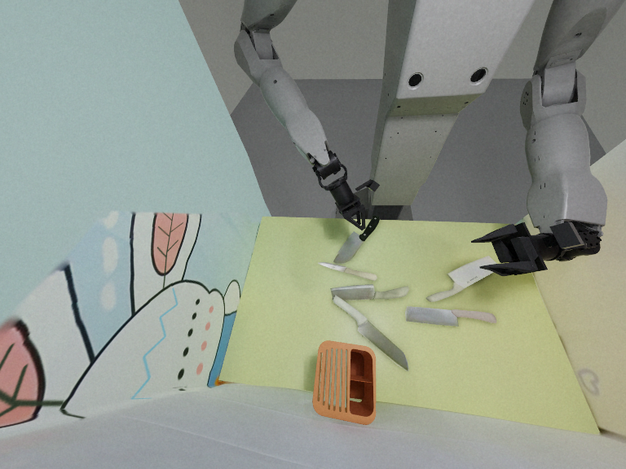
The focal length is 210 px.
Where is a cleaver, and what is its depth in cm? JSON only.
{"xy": [359, 292], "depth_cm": 75.1}
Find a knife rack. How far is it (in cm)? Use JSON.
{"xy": [332, 372], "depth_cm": 48.3}
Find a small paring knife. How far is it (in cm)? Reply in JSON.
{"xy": [373, 278], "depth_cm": 76.8}
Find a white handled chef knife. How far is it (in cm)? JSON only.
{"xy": [398, 359], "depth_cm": 64.3}
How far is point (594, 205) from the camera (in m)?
0.452
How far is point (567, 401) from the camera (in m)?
0.560
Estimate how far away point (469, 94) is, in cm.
45.1
